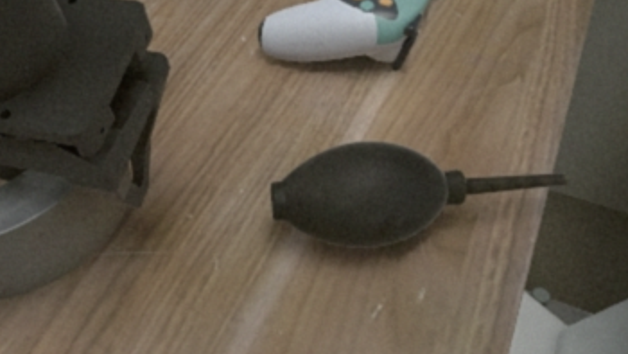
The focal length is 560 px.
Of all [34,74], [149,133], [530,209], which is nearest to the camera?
[34,74]

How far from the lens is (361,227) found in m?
0.267

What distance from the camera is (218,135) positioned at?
0.353 metres

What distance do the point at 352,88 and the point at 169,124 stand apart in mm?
124

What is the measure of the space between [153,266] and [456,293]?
0.155 meters

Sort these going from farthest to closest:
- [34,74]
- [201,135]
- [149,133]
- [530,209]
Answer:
1. [201,135]
2. [530,209]
3. [149,133]
4. [34,74]

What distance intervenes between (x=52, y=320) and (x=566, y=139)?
4.335ft

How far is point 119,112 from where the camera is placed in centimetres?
21.3

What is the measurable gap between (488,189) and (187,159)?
0.171 metres

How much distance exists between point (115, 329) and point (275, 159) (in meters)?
0.137

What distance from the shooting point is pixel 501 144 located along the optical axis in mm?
355

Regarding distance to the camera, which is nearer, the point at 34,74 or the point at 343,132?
the point at 34,74

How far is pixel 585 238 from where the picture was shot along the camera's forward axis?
139.7 centimetres

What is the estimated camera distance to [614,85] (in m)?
1.240

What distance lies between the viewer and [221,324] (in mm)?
268

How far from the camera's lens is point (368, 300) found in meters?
0.280

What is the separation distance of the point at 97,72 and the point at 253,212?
139 millimetres

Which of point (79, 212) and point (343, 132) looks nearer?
point (79, 212)

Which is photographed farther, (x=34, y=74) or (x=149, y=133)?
(x=149, y=133)

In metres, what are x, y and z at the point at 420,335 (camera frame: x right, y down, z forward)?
(0.049, 0.075, 0.270)

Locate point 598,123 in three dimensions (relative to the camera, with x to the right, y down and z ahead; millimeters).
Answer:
(614, -115, 1313)

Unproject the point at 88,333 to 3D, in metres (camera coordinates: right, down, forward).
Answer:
(-0.110, 0.076, 0.261)

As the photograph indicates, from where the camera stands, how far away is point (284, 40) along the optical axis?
14.97 inches
